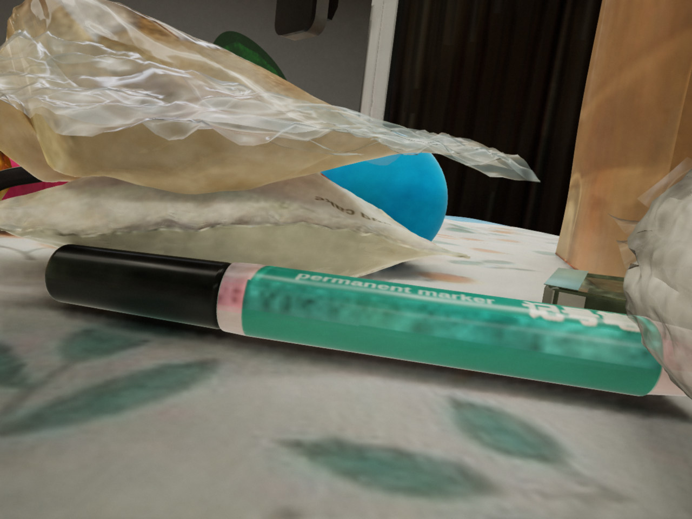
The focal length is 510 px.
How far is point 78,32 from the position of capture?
114 mm

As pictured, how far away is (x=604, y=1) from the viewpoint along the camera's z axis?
1.186 ft

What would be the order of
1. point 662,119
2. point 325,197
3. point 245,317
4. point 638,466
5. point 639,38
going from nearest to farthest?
1. point 638,466
2. point 245,317
3. point 325,197
4. point 662,119
5. point 639,38

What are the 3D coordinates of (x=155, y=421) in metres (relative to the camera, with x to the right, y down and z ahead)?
(-0.029, 0.025, 0.078)

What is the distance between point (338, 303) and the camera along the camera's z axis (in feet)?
0.359

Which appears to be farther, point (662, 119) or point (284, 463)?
point (662, 119)

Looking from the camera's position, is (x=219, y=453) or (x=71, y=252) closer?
(x=219, y=453)

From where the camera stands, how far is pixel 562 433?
8.9 centimetres

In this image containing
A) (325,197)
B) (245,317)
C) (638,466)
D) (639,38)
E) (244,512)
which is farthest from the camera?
(639,38)

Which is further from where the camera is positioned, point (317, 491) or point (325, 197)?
point (325, 197)

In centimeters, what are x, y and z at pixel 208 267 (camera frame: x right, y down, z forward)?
(-3.1, 0.2, 11.6)

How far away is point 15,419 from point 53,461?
0.015 meters

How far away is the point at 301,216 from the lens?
0.424ft

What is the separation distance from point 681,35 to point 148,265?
209mm

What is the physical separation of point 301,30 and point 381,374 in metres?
0.122

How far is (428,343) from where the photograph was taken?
0.351 ft

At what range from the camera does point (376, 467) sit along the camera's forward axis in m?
0.072

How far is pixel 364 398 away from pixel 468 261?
21.8 centimetres

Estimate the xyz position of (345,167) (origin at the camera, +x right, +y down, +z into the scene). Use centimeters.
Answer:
(0.0, -3.9, 22.1)

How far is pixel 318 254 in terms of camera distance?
5.29 inches

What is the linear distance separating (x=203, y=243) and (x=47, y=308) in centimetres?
4.0

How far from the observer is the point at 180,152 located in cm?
11.5
